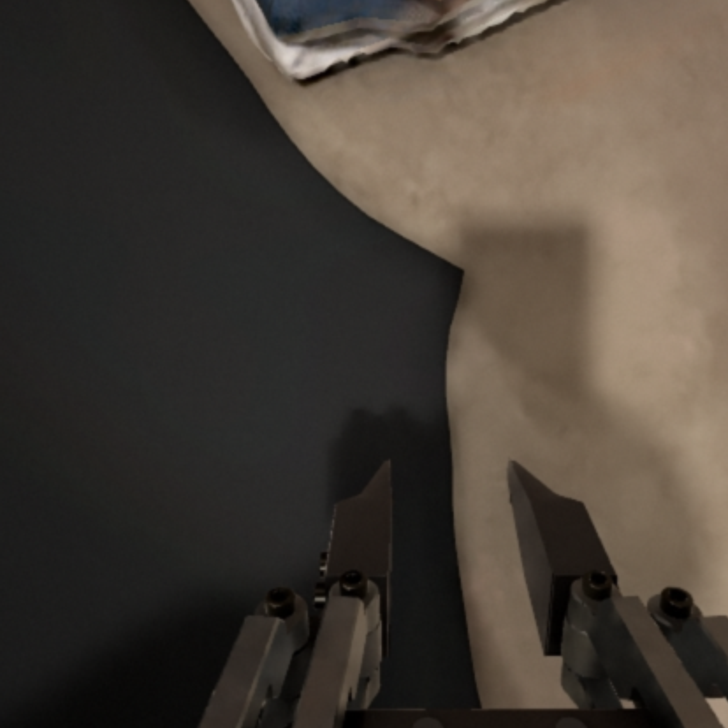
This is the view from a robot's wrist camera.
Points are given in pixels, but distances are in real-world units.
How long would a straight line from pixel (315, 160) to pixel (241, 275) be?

0.047 meters.

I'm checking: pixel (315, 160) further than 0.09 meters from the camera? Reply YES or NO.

YES.

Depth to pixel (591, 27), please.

0.218 meters.

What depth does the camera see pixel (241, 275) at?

0.213 meters.

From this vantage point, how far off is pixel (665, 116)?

0.216 meters.

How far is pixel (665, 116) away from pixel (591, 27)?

0.041 meters.

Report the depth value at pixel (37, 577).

0.210 meters.

